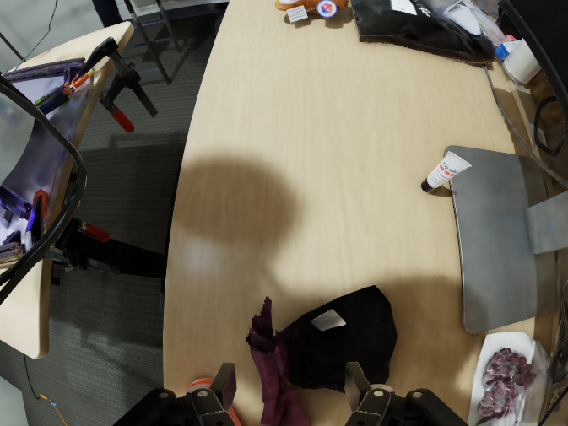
1. Check if point (411, 118) is closer to camera than the white tube located at (447, 170). Answer yes or no.
No
2. How much larger is the depth of point (486, 83) than that of the purple cloth located at (289, 407)? Give it in millimeters.
152
3. Compute the depth of point (424, 136) in camera coordinates. Give it in millimeters.
326
